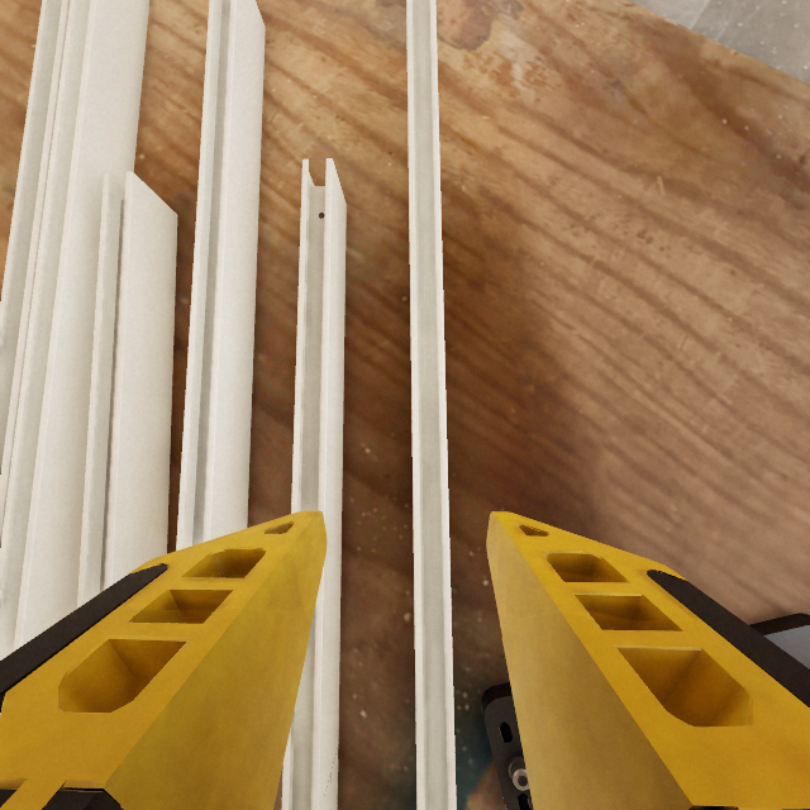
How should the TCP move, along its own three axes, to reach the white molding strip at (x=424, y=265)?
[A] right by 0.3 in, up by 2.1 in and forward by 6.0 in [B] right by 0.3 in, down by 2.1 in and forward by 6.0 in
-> A
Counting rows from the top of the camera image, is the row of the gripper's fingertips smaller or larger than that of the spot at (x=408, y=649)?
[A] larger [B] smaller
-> B
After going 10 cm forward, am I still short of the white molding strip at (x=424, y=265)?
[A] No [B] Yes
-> B
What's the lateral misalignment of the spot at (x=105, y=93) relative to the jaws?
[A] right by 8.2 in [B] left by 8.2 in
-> B
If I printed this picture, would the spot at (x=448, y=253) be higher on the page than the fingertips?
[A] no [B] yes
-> B
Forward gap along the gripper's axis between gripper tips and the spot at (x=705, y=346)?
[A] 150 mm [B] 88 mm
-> A
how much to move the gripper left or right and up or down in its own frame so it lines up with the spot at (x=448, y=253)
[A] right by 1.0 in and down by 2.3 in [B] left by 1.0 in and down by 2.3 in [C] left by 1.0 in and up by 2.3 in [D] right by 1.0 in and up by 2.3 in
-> D
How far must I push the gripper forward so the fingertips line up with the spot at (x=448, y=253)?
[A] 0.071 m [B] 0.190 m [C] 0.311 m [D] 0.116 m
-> B
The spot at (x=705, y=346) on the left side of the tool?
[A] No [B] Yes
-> A
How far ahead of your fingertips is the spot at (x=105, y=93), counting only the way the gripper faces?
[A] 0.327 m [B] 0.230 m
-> B
